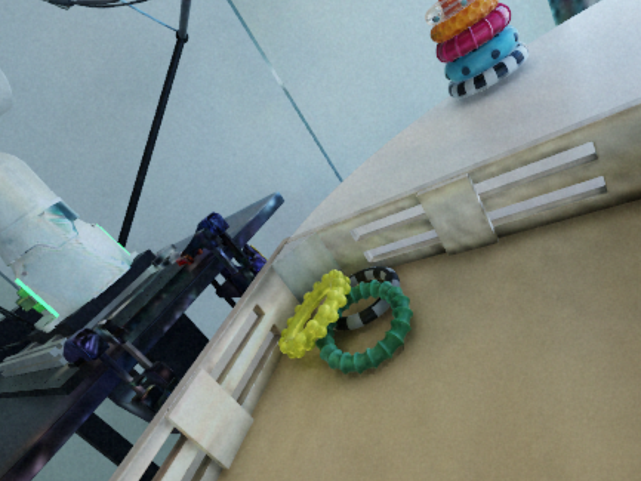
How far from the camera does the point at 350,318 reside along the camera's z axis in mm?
243

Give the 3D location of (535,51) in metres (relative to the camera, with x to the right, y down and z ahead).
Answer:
(0.296, -0.259, 0.560)

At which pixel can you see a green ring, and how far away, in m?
(378, 354), 0.204 m

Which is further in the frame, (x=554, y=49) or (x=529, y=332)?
(x=554, y=49)

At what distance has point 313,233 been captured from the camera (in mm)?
293

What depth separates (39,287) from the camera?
52.6cm

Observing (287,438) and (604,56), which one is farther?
(604,56)

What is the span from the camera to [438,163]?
417 millimetres

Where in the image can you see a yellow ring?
[293,342]

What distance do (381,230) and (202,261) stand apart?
388 mm

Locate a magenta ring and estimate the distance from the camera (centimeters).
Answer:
(474, 40), 50.1 centimeters

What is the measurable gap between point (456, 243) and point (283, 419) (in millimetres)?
153

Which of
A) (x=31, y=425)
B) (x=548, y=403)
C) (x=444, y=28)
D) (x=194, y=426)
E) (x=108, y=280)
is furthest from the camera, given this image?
(x=108, y=280)

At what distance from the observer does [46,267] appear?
1.725 ft

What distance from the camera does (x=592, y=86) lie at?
1.181 feet

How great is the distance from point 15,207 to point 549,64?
2.314 ft

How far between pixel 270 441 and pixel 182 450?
4.6cm

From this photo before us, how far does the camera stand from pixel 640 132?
18.9 centimetres

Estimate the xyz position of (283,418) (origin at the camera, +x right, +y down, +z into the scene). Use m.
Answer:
(-0.022, 0.104, 0.213)

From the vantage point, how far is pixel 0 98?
557 mm
